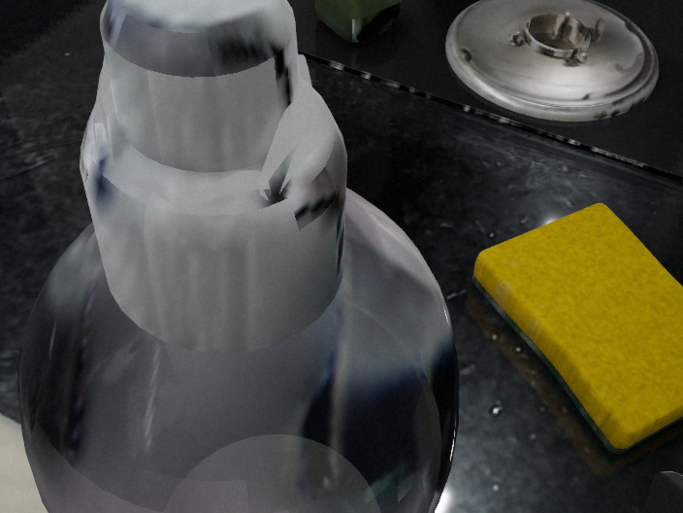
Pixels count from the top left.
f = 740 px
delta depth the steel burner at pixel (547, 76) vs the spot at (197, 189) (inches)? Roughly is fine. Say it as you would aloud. Fifteen inches
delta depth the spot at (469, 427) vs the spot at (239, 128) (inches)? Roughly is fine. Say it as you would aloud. Ten inches
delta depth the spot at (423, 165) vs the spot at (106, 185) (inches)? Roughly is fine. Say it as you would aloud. Thirteen inches
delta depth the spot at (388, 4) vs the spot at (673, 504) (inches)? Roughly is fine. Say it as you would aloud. Fifteen inches
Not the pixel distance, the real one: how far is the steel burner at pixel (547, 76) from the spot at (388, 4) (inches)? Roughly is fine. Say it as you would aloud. Four inches
